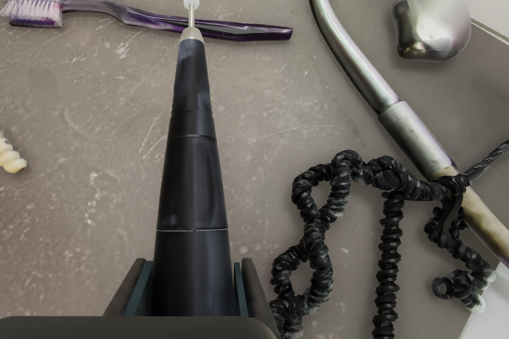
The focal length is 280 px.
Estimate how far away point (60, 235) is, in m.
0.166
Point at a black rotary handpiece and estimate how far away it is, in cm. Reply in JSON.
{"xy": [181, 222], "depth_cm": 9.0}
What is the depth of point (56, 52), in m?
0.193
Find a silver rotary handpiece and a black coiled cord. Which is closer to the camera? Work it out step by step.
Silver rotary handpiece: at (367, 82), depth ≈ 17.5 cm
Black coiled cord: at (485, 275), depth ≈ 14.9 cm
Compare the depths: 14.9 < 17.5
Closer to the camera: black coiled cord
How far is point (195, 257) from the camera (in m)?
0.087
